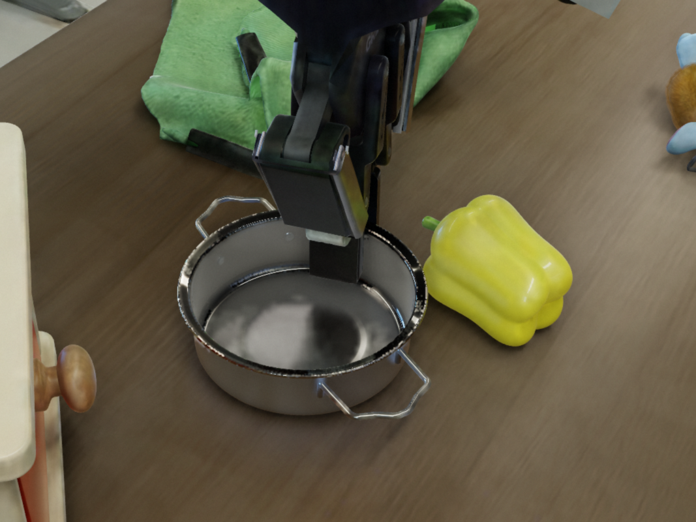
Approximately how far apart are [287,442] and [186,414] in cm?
4.2

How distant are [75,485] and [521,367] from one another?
0.182m

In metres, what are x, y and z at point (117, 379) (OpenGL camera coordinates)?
(-0.092, -0.047, -0.451)

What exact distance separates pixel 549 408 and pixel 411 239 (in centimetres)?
11.3

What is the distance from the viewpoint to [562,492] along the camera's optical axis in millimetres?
417

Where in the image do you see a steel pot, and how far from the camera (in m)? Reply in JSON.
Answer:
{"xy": [361, 338], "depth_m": 0.472}

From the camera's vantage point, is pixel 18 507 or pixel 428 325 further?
pixel 428 325

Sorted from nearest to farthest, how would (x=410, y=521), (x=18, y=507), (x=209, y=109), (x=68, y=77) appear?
(x=18, y=507) → (x=410, y=521) → (x=209, y=109) → (x=68, y=77)

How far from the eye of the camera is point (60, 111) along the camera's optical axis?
0.593m

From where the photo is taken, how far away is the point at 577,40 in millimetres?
669

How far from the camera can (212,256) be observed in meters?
0.472

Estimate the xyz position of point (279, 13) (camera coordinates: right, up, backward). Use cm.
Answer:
(-2.3, 8.5, -38.8)

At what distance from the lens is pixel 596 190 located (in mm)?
558

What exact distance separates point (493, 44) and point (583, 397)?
0.906 ft

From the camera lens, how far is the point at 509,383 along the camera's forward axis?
0.458 meters

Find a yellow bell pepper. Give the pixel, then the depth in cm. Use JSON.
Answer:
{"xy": [468, 246], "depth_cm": 46.0}

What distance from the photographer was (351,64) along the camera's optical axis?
1.280ft

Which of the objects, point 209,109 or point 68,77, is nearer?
point 209,109

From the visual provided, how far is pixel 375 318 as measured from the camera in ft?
1.580
